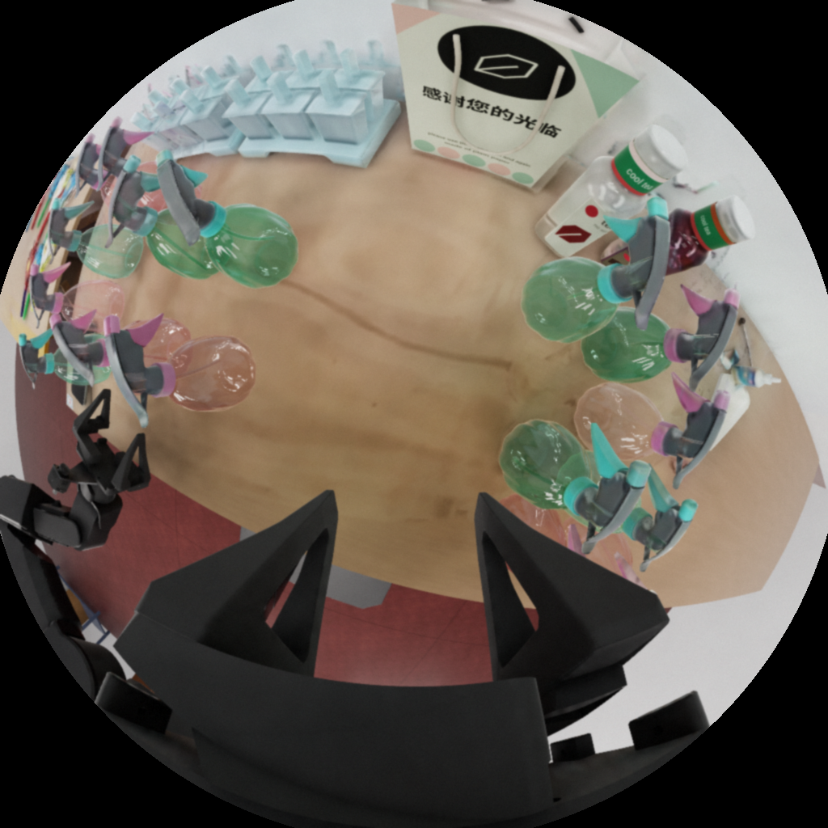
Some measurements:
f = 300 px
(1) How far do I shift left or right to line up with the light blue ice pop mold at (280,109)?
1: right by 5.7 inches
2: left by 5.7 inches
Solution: 2: left by 5.7 inches
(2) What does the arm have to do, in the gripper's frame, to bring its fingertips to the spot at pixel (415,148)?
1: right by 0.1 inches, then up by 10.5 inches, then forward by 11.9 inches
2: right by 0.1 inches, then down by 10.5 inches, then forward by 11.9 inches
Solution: 1: right by 0.1 inches, then up by 10.5 inches, then forward by 11.9 inches
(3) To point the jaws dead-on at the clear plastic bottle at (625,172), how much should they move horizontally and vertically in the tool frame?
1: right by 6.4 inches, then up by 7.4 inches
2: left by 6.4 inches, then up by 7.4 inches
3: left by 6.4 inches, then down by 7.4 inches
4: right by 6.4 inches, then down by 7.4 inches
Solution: 1: right by 6.4 inches, then up by 7.4 inches
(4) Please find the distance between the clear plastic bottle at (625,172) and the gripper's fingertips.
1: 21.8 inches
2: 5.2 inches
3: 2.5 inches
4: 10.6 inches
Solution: 4: 10.6 inches
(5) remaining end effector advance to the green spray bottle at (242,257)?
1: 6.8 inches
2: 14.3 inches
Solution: 1: 6.8 inches
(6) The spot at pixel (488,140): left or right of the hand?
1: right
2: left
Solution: 1: right
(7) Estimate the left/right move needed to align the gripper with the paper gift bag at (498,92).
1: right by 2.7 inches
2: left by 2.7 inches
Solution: 1: right by 2.7 inches
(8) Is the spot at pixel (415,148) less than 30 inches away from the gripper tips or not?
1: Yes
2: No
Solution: 1: Yes
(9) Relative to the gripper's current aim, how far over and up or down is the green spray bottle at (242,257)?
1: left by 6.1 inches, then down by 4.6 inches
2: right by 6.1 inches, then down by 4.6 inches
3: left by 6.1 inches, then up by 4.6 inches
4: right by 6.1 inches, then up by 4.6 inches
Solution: 3: left by 6.1 inches, then up by 4.6 inches
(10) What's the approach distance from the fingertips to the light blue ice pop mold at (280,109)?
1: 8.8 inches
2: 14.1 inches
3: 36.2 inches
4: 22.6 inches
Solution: 1: 8.8 inches
